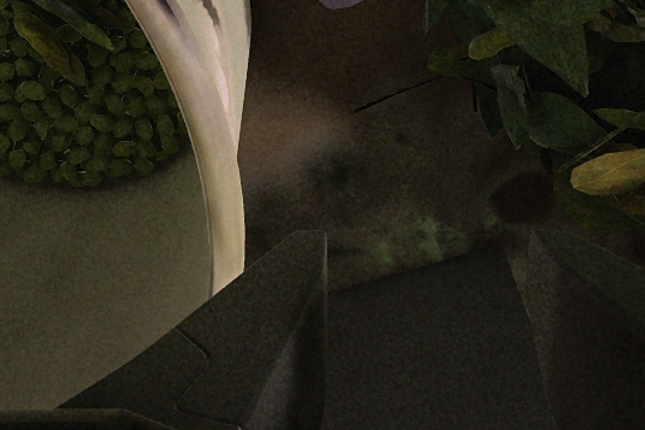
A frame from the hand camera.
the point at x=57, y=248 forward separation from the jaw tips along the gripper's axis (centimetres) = 28.4
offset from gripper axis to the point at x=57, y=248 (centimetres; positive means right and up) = -15.4, -14.6
